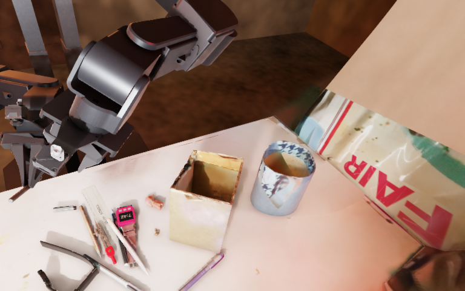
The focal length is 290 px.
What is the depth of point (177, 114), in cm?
213.4
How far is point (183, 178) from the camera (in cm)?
56.2
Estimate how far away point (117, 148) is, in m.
0.385
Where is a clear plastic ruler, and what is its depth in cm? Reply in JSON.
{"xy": [94, 207], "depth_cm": 63.6}
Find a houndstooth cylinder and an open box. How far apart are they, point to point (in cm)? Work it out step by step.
Houndstooth cylinder: at (269, 196), depth ~ 64.9 cm
Open box: at (198, 227), depth ~ 55.3 cm
Difference across the image ~ 15.2 cm
Depth difference = 64.9 - 55.3 = 9.6 cm
Distance = sqrt(difference across the image**2 + depth difference**2) = sqrt(15.2**2 + 9.6**2) = 18.0 cm
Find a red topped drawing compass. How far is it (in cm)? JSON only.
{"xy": [108, 249], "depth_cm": 56.6}
